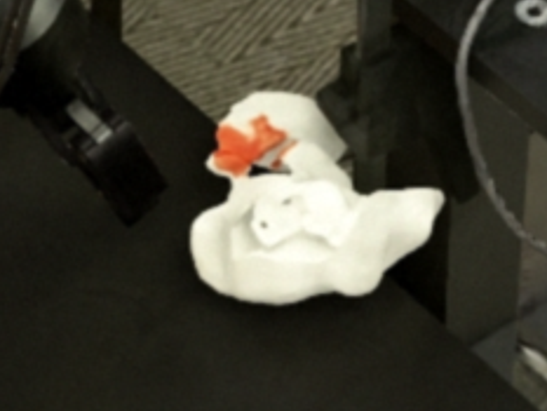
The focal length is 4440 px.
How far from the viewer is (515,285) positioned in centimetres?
267.0

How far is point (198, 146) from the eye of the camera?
2395mm

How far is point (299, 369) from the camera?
228.7 centimetres

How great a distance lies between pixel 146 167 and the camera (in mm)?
2171

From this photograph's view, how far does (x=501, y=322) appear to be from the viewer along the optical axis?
2.687 m

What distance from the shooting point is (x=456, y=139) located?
2.371 m

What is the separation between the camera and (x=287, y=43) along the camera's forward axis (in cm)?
346.5

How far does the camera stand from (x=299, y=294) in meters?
2.281
